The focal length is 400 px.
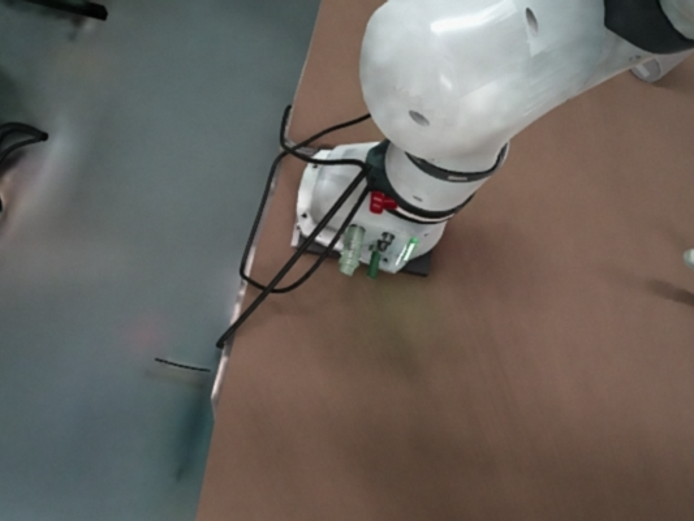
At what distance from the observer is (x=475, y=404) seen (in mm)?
556

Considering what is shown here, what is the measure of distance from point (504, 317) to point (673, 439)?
31.1cm

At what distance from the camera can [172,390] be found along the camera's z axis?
116.8cm

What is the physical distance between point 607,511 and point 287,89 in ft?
4.90

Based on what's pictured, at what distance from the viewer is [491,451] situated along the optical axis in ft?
1.78

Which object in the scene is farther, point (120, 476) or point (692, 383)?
point (120, 476)

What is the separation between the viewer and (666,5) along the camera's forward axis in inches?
7.95

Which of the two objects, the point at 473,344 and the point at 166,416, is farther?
the point at 166,416

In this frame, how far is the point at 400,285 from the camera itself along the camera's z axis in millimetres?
586

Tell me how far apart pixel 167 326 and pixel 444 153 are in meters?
1.17

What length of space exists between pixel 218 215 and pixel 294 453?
979mm

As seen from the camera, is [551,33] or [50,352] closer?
[551,33]

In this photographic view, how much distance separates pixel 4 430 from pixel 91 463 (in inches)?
9.62

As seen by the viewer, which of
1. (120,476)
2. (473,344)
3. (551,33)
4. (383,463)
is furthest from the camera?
(120,476)

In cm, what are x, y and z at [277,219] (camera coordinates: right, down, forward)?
(-10.1, -6.0, 58.6)

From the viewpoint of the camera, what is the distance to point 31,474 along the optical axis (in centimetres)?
106.7

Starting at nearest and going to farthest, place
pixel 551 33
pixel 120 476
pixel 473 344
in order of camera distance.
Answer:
pixel 551 33 < pixel 473 344 < pixel 120 476

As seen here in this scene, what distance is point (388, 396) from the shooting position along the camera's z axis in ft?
1.78

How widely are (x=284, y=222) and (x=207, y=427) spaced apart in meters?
0.84

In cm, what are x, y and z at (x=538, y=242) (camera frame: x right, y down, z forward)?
(31.3, -2.9, 64.0)

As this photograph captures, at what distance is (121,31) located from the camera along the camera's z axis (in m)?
1.46

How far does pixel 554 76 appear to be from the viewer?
22.6 centimetres

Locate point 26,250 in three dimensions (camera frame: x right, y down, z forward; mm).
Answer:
(-960, -29, 1212)
